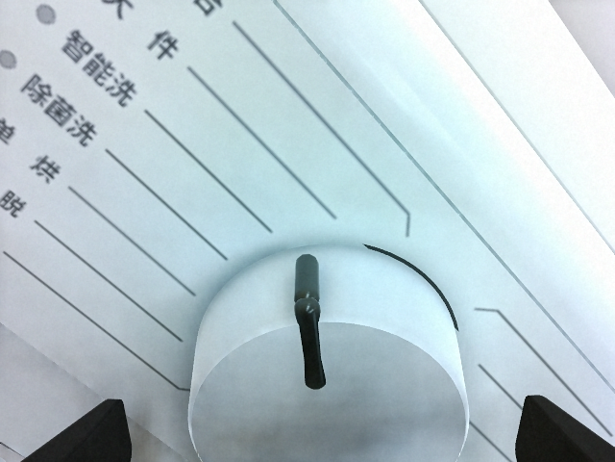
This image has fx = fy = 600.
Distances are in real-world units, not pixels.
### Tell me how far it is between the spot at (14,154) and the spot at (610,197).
6.7 inches

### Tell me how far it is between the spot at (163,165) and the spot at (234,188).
0.5 inches

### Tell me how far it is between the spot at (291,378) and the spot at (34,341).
2.4 inches

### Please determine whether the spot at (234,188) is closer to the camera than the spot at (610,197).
yes

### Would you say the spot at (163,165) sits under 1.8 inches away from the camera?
no

